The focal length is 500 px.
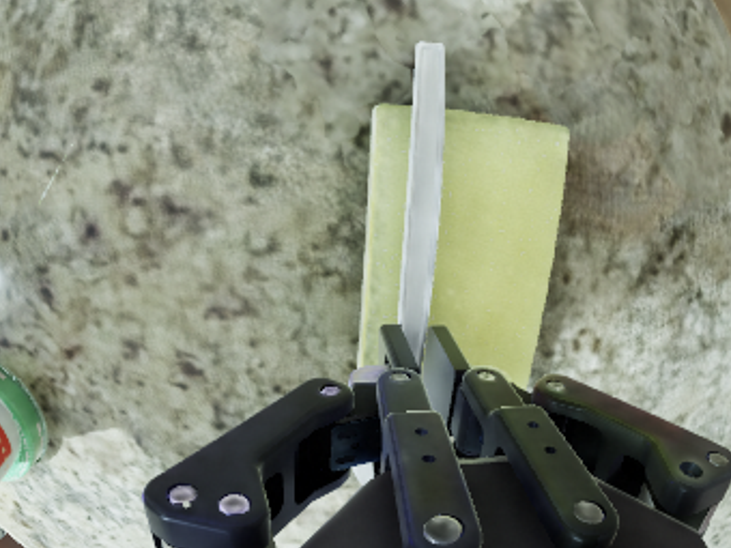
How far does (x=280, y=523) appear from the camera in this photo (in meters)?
0.101

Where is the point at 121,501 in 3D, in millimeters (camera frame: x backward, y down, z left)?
(-223, 121, 128)

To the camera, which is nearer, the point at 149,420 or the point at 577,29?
the point at 577,29

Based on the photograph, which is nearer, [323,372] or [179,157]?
[179,157]

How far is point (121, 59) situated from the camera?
0.525 feet

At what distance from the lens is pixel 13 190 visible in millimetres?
170

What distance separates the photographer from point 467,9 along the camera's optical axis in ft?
0.545

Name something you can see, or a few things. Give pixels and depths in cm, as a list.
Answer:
- spoon [424, 205]: 15.7 cm
- green lid [24, 411]: 19.1 cm

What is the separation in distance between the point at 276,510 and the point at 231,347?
10.8 cm

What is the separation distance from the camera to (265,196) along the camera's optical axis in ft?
0.597

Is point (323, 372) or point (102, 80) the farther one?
point (323, 372)

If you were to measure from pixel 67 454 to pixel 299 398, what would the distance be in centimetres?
18.1

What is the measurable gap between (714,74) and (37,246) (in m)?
0.309

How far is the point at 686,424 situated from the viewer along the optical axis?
23.7 cm

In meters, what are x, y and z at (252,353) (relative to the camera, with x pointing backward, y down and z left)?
(-0.201, 0.033, 0.047)

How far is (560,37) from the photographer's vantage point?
171mm

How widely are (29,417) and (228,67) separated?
7.25 inches

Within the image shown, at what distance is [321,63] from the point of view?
0.553ft
